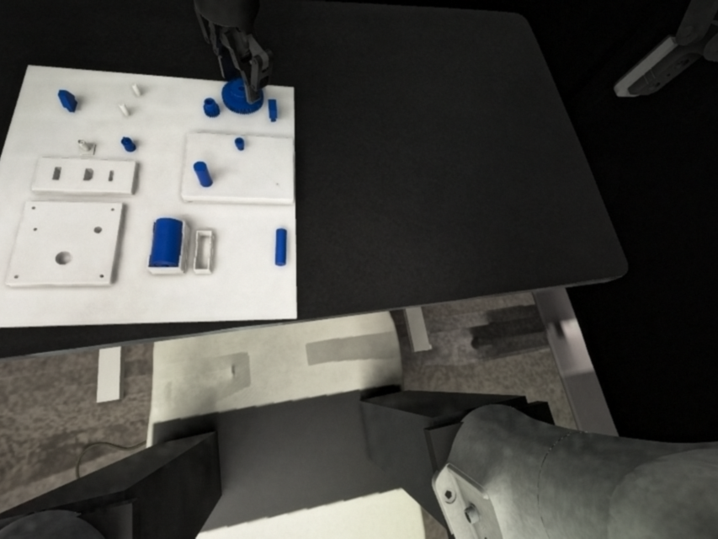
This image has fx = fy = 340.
- Depth to the blue thick cylinder at (170, 254), please.
- About 0.41 m.
- What's the depth of point (385, 417) in this frame?
- About 0.68 m.
- Compute the depth of point (194, 108) in camera coordinates.
- About 0.52 m.
- Checking: how far is the white task board at (52, 214) from my camera right now?
- About 0.42 m.
- Which object has the greater depth, point (113, 191) or point (460, 393)?
- Point (460, 393).
- what is distance of point (357, 370) to the camera
- About 0.94 m.
- In three-dimensional space, how far apart are point (357, 370) and the blue thick cylinder at (170, 254)?
- About 0.65 m.
- Would point (448, 14) be farther from the viewpoint than point (551, 254)? True or false?
- True.
